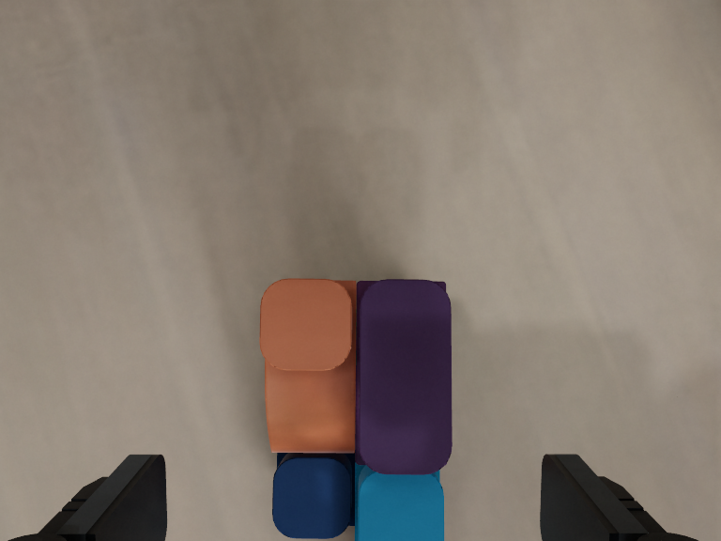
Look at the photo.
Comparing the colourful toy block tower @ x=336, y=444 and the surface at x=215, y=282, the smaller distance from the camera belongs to the colourful toy block tower @ x=336, y=444.
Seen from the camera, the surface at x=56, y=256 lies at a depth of 295 millimetres.
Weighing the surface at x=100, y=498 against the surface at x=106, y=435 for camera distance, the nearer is the surface at x=100, y=498.
